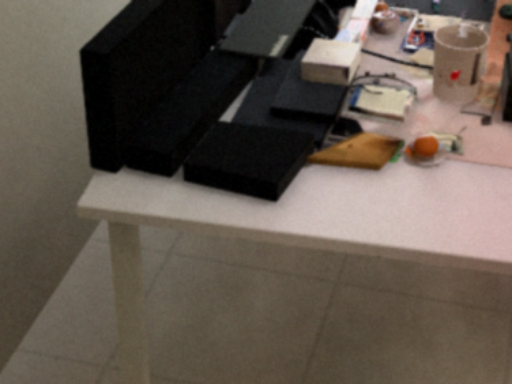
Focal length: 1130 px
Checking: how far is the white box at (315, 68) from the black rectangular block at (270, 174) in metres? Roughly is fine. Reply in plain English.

In the real scene, the white box at (315, 68) and the black rectangular block at (270, 174) are separated by 0.3 meters, point to point.

